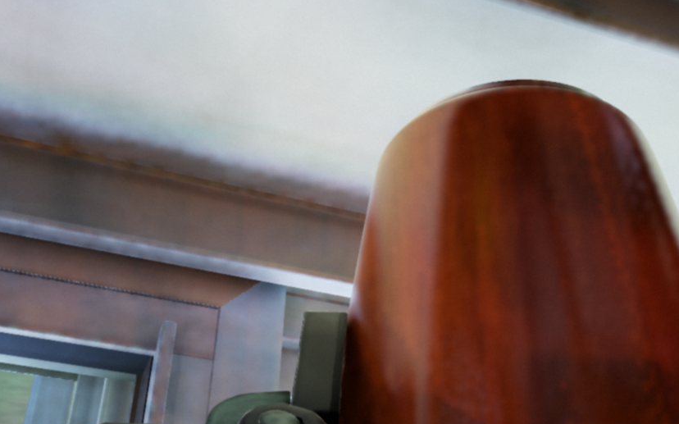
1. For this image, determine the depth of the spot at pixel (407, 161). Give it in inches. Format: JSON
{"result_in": 6.4}
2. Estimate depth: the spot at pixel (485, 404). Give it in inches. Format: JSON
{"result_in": 4.8}
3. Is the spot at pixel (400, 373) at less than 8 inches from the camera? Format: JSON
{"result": true}
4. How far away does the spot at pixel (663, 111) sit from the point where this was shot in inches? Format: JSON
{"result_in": 8.4}
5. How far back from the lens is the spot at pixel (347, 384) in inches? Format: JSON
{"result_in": 5.8}
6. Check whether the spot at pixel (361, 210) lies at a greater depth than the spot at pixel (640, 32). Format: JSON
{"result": true}
